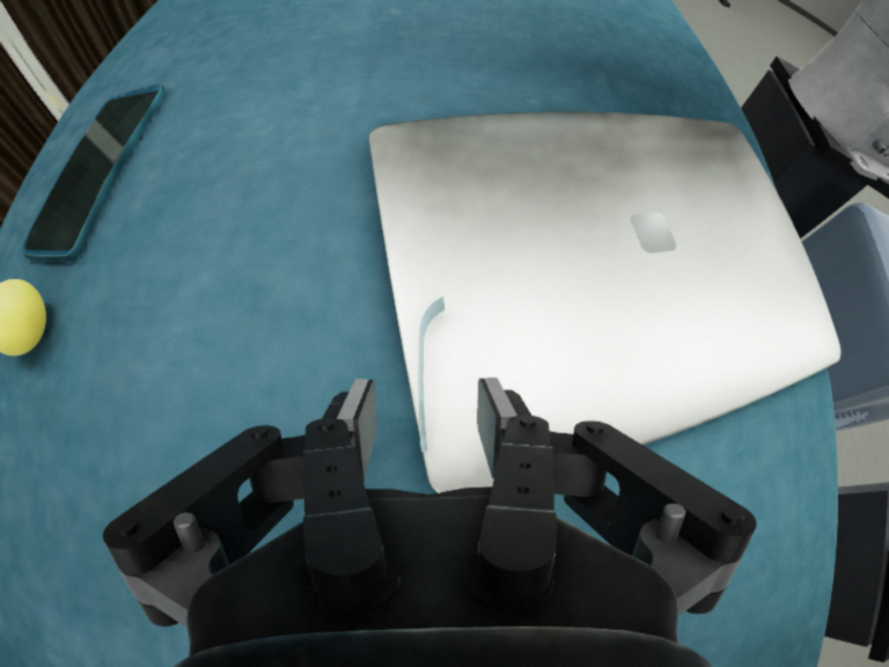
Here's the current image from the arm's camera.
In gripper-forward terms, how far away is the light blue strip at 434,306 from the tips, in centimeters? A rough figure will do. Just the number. 4
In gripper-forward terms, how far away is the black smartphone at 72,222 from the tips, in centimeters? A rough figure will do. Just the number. 9
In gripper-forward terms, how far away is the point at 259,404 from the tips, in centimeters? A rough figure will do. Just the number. 4
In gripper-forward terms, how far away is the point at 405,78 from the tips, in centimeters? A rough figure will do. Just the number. 17
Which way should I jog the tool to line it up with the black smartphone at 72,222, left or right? left
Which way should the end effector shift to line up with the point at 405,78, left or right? left
